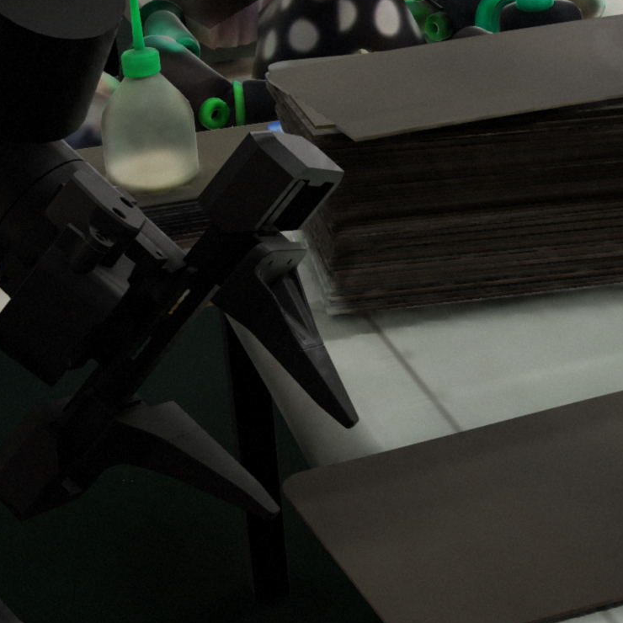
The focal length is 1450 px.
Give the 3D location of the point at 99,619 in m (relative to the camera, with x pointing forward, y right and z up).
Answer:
(1.796, -0.263, -0.383)

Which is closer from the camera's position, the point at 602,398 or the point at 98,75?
the point at 98,75

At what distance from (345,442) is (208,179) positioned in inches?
15.41

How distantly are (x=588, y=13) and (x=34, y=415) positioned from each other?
913 mm

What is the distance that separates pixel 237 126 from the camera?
1130mm

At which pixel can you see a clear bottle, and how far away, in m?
(154, 148), 0.999 m

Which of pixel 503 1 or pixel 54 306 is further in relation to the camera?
pixel 503 1

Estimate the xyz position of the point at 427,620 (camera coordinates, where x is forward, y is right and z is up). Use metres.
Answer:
(0.536, 0.043, -0.115)

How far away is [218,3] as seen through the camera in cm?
133.2

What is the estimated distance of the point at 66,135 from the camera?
1.864 ft

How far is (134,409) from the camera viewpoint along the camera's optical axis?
59.6 centimetres

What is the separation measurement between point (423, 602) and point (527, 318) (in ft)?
0.844

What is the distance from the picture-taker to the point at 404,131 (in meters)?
0.719

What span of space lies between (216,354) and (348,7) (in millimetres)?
1305

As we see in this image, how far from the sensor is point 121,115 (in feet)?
3.269

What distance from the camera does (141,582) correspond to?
186.2 centimetres

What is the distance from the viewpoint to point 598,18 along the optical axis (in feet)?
2.886

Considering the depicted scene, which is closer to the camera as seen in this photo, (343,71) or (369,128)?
(369,128)
